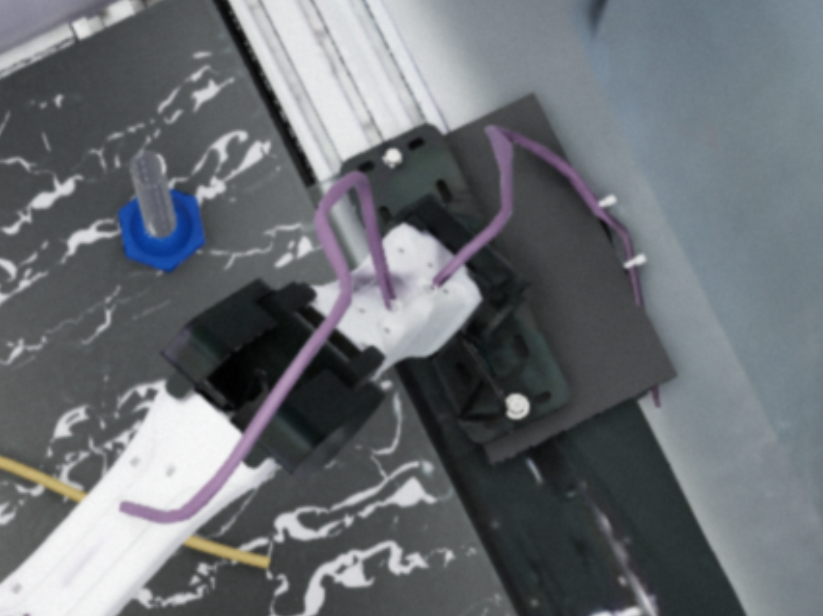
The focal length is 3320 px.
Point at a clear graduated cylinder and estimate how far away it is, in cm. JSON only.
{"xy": [167, 230], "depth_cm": 206.1}
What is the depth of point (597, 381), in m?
2.078
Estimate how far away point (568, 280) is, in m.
2.089
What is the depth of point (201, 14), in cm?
212.1
